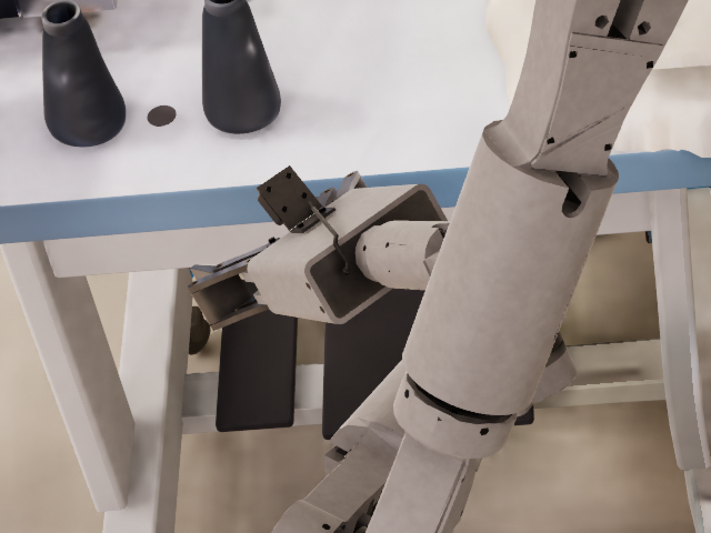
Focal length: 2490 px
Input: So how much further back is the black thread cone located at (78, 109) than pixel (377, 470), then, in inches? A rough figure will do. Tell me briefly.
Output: Roughly 24 inches.
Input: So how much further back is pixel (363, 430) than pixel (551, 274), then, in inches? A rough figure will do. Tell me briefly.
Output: Roughly 8 inches.
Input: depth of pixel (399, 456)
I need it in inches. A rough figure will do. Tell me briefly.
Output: It's 43 inches away.
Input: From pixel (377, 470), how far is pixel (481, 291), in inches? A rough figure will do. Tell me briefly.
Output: About 8 inches.
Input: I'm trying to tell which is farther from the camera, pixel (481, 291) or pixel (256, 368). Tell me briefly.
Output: The farther one is pixel (256, 368).
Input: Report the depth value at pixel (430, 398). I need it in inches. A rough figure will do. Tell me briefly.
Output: Close to 43 inches.
